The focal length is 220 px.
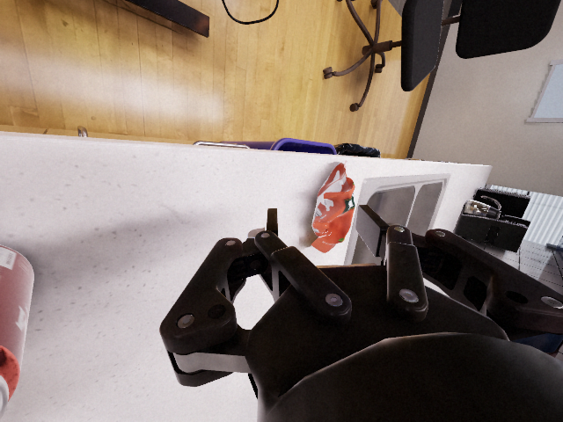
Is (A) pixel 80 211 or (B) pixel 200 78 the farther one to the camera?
(B) pixel 200 78

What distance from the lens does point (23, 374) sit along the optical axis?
0.572ft

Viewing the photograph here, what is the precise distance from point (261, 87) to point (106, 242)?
1221mm

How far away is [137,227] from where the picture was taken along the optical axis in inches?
7.82

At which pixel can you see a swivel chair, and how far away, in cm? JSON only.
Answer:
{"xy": [420, 32], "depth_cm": 120.7}

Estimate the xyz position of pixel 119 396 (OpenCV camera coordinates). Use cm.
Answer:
(-17.2, 19.6, 23.5)

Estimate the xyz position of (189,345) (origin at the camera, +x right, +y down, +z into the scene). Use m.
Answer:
(-0.029, 0.042, 0.070)

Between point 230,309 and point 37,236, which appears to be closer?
point 230,309

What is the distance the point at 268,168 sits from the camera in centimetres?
28.1

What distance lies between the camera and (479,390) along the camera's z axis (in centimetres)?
3.2

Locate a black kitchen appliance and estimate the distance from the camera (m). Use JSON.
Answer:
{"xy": [476, 228], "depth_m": 1.610}

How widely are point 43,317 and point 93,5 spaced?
3.270 feet

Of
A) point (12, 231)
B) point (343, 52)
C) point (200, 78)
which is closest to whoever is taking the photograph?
point (12, 231)

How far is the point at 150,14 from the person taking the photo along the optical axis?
0.804 metres

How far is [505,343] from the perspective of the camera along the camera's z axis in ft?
0.131

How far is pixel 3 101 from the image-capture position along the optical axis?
64.3 cm

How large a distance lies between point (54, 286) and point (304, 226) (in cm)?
29.5

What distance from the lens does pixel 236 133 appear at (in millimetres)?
1171

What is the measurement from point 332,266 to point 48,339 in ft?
0.779

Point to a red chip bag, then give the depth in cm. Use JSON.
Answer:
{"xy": [340, 199], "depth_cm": 30.3}
